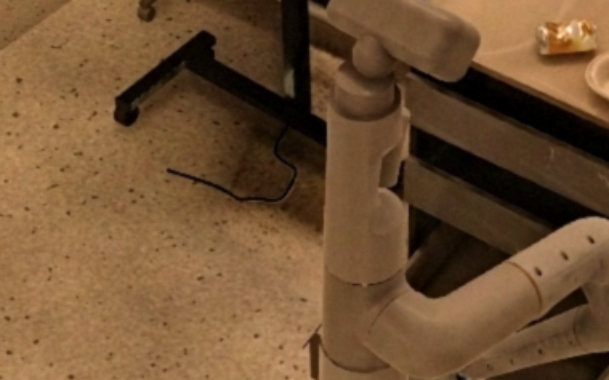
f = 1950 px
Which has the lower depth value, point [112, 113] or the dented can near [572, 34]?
the dented can near [572, 34]

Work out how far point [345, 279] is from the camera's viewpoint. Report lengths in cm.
327 cm

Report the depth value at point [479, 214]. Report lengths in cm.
395 cm

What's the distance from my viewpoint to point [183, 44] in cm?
507 cm

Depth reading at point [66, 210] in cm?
466 cm

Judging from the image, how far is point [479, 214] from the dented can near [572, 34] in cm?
47 cm

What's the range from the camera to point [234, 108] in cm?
490 cm

